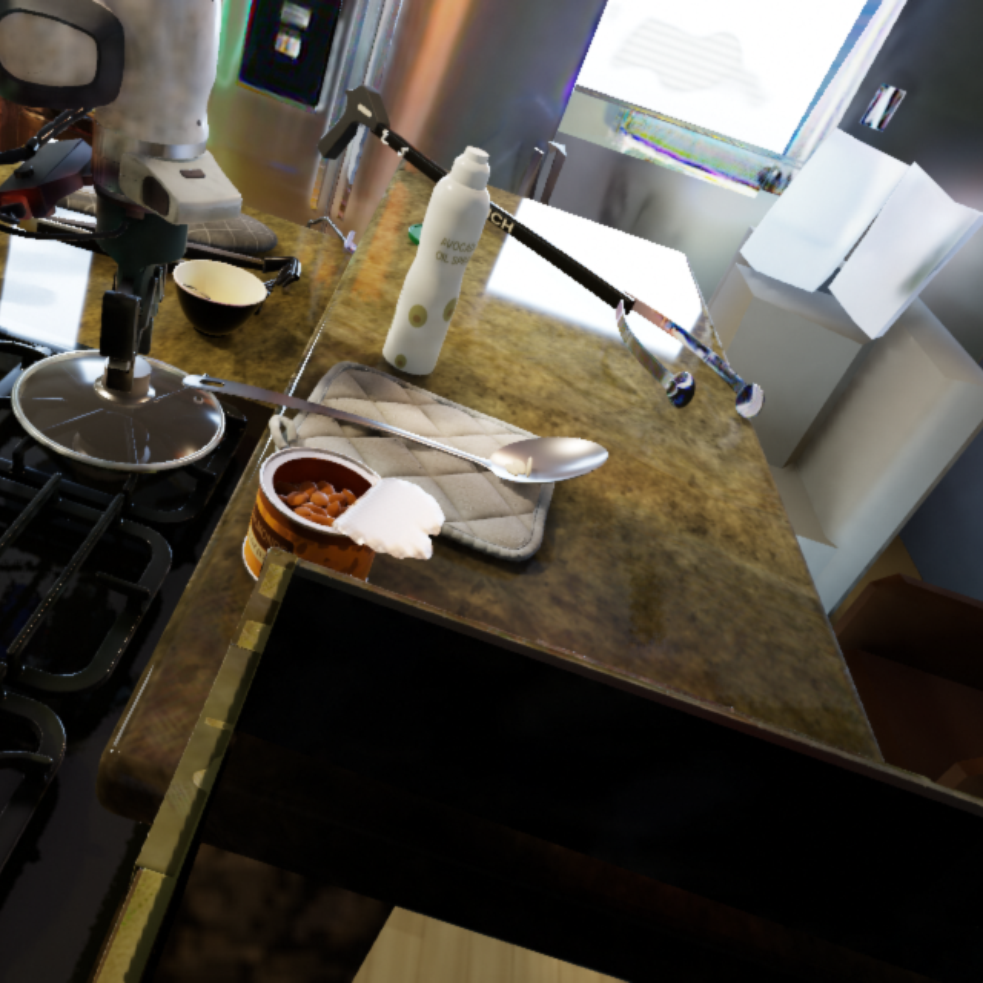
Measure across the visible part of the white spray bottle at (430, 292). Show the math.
True span: about 20.4 cm
Edge pixels: (404, 371), (478, 149)
Span in pixels = sqrt((478 - 404)^2 + (371 - 149)^2) = 234 px
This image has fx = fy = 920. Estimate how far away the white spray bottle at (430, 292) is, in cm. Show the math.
Depth = focal length * true span / span in pixels = 920 * 20.4 / 234 = 80.2 cm
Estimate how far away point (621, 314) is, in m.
1.08
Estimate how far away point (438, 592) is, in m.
0.62
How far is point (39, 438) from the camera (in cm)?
80.0
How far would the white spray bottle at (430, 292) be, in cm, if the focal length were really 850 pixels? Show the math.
Depth = focal length * true span / span in pixels = 850 * 20.4 / 234 = 74.1 cm
